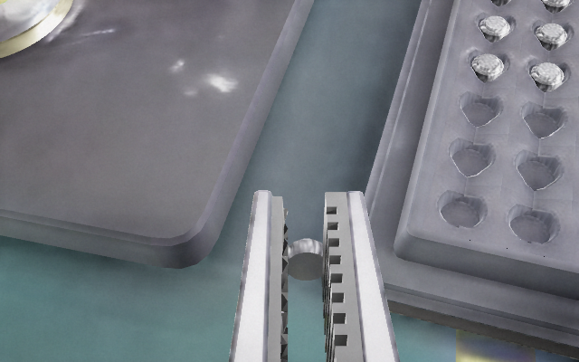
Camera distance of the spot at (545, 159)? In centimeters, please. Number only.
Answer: 17.5
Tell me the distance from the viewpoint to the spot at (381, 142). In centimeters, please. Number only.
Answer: 19.4
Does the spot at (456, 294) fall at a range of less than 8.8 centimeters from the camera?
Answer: No
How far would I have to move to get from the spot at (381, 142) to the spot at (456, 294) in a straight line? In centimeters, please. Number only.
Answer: 5.6
